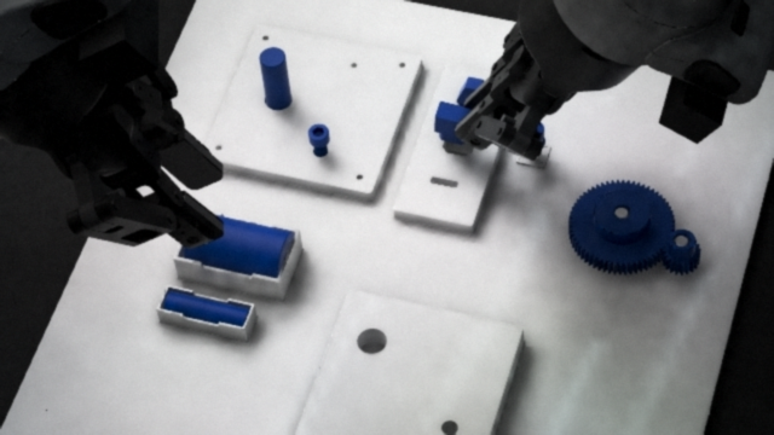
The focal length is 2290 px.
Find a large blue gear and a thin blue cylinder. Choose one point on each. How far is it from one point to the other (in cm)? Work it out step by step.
Large blue gear: pixel (599, 225), depth ~ 133.3 cm
Thin blue cylinder: pixel (209, 314), depth ~ 132.0 cm
Difference across the image ~ 23.2 cm
Depth difference = 133.3 - 132.0 = 1.3 cm
Distance = sqrt(difference across the image**2 + depth difference**2) = sqrt(23.2**2 + 1.3**2) = 23.2 cm
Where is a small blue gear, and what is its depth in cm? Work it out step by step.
Position in the image: (671, 251)
Opposite edges: (681, 229), (681, 275)
Size in the image = 275 - 229 = 46 px
True size ~ 2.7 cm
Distance = focal length * true size / size in the image = 2290 * 2.7 / 46 = 134.4 cm
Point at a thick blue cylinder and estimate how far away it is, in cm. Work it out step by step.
Position in the image: (253, 253)
Opposite edges: (233, 271), (244, 221)
Size in the image = sqrt((244 - 233)**2 + (271 - 221)**2) = 51 px
True size ~ 3.0 cm
Distance = focal length * true size / size in the image = 2290 * 3.0 / 51 = 134.7 cm
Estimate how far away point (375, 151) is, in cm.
138.9
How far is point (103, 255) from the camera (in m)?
1.365
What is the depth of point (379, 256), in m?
1.353
